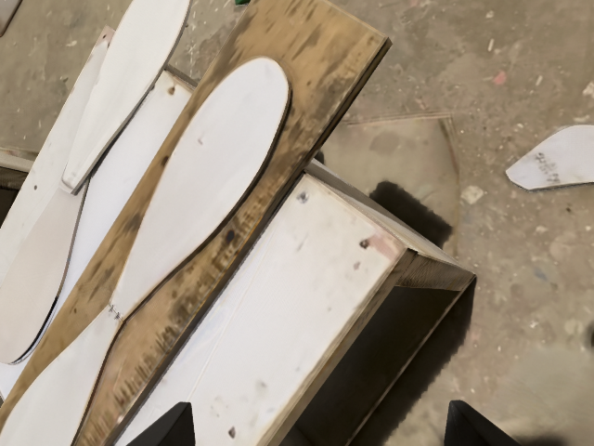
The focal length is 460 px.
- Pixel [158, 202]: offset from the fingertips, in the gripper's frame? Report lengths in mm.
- Left by 106 millimeters, down by 17 millimeters and forward by 210 millimeters
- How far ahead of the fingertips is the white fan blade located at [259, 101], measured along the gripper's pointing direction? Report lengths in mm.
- 204 millimeters
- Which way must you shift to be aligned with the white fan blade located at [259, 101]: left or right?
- Left
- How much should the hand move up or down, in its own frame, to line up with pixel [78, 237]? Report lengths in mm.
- Down by 62 millimeters
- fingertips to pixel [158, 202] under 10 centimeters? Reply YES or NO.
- NO
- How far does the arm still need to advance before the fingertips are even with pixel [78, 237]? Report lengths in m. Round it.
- 0.25 meters
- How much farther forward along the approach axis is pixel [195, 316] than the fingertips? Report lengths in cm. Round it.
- 17 centimeters
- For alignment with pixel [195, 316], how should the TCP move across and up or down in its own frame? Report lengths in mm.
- Left by 76 millimeters and down by 79 millimeters
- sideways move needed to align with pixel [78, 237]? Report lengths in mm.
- Left by 190 millimeters
